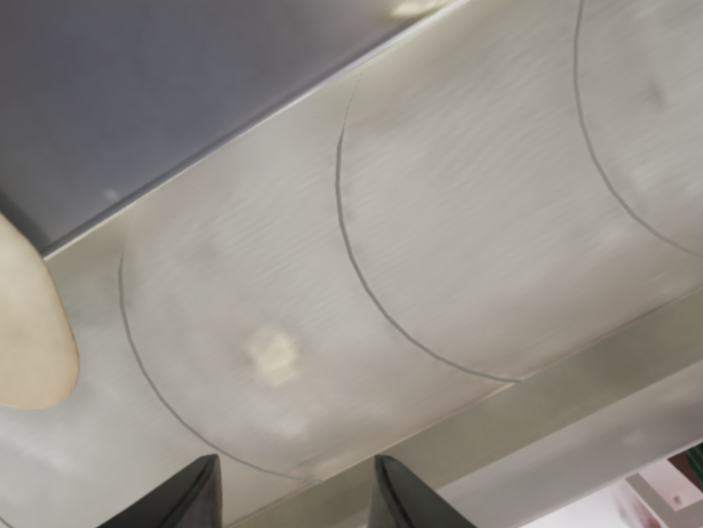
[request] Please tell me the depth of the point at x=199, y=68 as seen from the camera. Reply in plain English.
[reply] That's 157 mm.
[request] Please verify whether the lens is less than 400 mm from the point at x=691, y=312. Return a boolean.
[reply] True
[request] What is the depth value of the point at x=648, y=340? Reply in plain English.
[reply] It's about 216 mm away.
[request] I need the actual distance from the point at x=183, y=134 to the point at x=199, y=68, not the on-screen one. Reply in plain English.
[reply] 22 mm or so.
